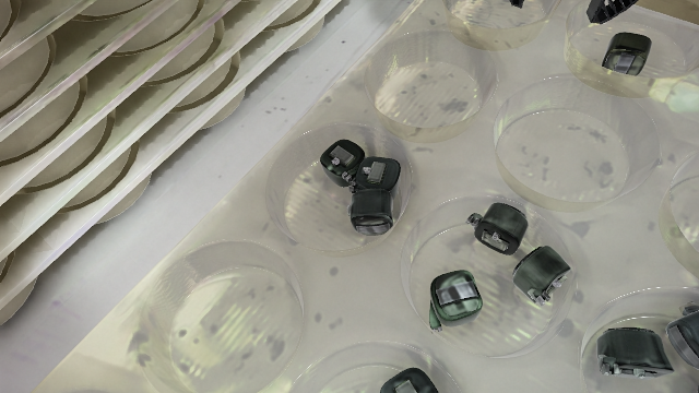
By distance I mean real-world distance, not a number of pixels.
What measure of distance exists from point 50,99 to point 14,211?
0.295 ft

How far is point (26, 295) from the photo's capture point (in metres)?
0.34

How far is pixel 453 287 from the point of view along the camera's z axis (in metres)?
0.26

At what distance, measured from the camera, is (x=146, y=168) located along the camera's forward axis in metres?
0.34

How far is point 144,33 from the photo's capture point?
0.31 meters

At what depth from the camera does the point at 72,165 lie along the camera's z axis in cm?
31.1

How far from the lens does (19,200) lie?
11.96 inches

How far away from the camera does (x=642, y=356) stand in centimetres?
22.6

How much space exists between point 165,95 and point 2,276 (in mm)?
194

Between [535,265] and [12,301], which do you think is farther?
[12,301]

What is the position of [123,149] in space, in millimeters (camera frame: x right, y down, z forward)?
(-163, -34, 319)

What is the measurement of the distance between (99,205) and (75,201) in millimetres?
19

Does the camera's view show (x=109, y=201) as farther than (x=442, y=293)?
Yes

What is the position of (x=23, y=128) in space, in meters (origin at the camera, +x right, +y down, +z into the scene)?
(-0.200, -0.042, 0.272)

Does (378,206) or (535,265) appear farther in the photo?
(378,206)

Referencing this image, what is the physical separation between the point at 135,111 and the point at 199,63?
0.302 ft

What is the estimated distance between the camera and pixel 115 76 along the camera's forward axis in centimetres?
30.8
